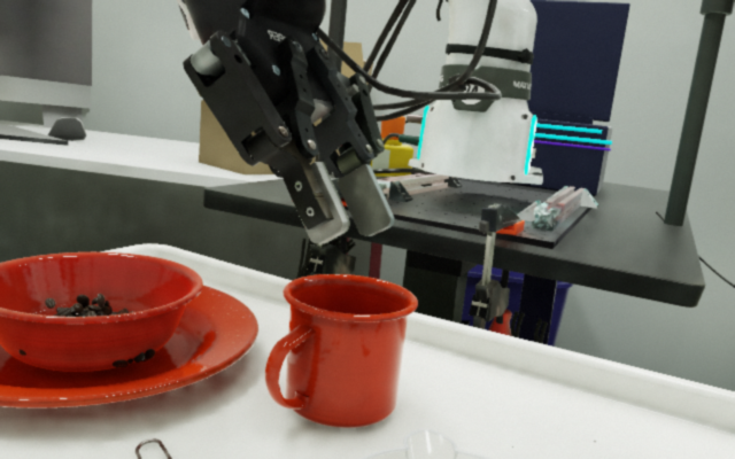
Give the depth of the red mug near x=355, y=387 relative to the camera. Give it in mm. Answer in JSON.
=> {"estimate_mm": 402}
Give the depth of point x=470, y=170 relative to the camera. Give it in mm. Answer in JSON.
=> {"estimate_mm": 797}
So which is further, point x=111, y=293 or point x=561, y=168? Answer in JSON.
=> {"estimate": "point x=561, y=168"}
